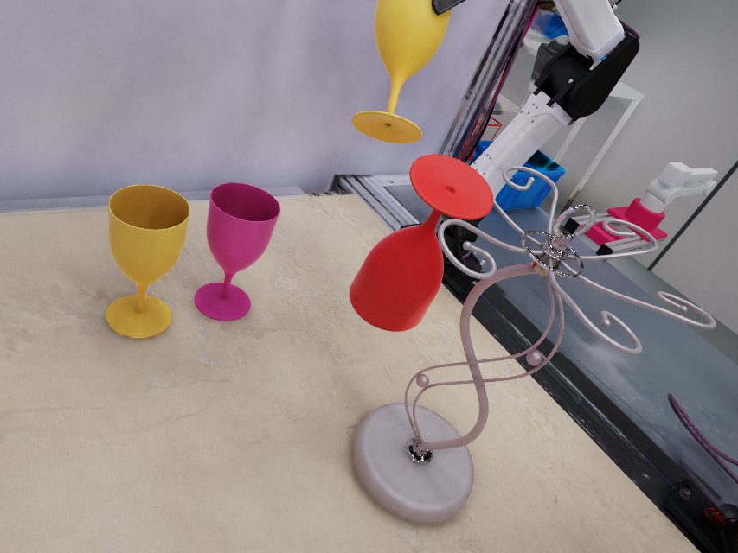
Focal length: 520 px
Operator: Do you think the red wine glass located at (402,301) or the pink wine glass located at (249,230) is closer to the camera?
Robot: I'd say the red wine glass.
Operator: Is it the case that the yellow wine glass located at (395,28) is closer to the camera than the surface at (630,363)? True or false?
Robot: true
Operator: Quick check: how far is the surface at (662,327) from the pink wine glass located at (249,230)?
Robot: 90.6 cm
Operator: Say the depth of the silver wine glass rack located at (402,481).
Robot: Maybe 57.2 cm.
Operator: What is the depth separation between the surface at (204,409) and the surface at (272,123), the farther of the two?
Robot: By about 35.6 cm.
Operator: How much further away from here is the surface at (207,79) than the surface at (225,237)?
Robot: 20.6 cm behind.
